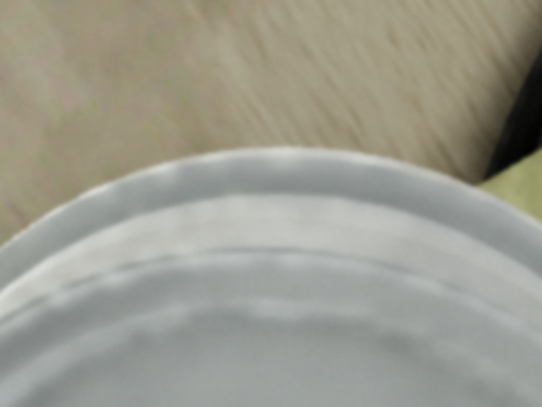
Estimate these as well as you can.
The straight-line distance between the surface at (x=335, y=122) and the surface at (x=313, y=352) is 0.11 metres.
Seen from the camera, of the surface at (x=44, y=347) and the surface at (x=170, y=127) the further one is the surface at (x=170, y=127).
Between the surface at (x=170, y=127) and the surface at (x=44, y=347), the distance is 0.11 metres.
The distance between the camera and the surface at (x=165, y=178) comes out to 0.13 metres.
